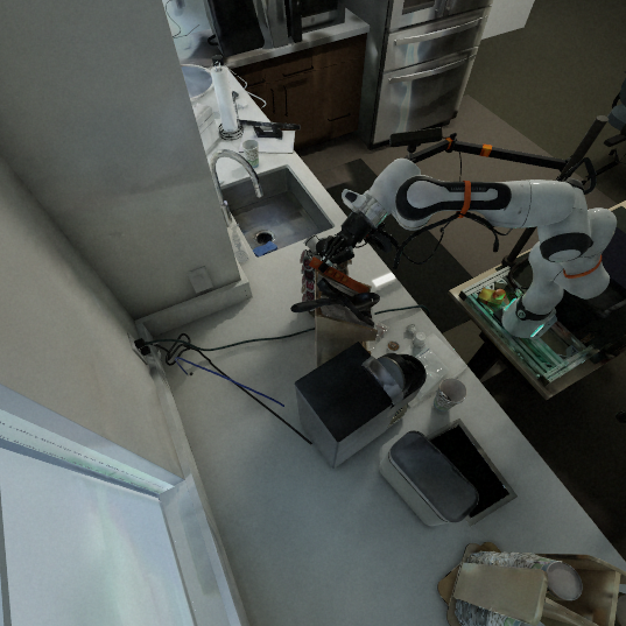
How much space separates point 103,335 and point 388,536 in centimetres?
98.3

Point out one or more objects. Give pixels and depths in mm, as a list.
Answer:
- bin (428,490): 884 mm
- coffee machine (368,396): 925 mm

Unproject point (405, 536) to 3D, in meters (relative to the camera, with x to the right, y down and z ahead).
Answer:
(0.277, 0.684, 0.999)

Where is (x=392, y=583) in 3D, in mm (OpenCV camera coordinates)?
(226, 781, 930)

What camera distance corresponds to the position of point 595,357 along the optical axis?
1469 millimetres

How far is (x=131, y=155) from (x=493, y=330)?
4.735 ft

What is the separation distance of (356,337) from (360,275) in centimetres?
57.2

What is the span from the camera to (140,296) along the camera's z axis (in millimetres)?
1279

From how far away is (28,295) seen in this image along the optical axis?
0.621 meters

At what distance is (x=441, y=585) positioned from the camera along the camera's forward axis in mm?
918

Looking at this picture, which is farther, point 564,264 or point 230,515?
point 564,264

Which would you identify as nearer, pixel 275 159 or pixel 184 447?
pixel 184 447

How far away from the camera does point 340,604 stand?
90.1 centimetres

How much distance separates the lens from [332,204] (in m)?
1.863

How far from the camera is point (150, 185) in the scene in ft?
3.371

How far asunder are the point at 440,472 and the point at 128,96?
1173 mm

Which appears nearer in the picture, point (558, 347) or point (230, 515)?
point (230, 515)

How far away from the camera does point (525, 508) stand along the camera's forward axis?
104.3cm
